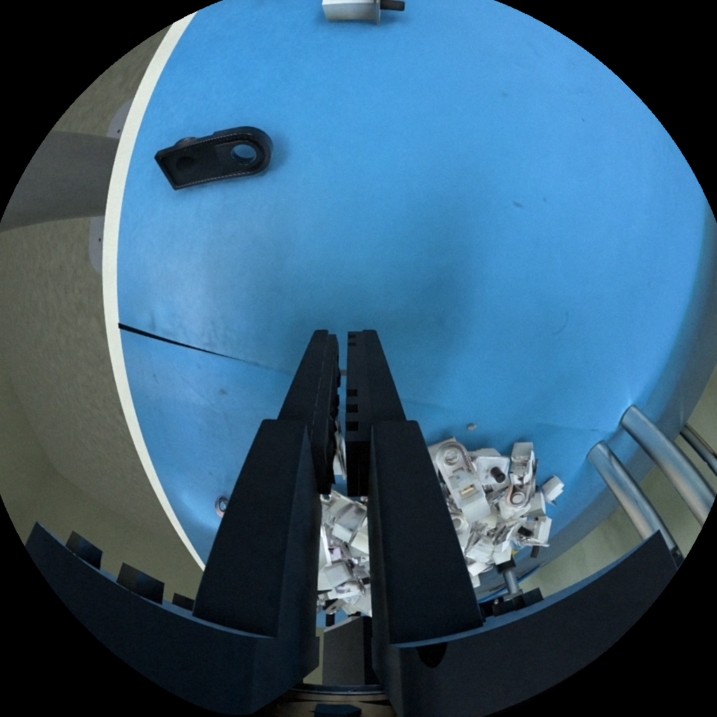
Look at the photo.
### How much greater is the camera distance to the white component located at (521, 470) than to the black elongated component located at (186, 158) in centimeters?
Around 6.1 centimeters.

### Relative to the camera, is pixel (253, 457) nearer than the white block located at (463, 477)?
Yep.

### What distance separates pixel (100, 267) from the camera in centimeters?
Around 48.6 centimeters.

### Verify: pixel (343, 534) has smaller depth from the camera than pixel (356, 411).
Nope.

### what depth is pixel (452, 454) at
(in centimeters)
Around 12.7 centimeters.

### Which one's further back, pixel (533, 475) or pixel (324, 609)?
Pixel (324, 609).

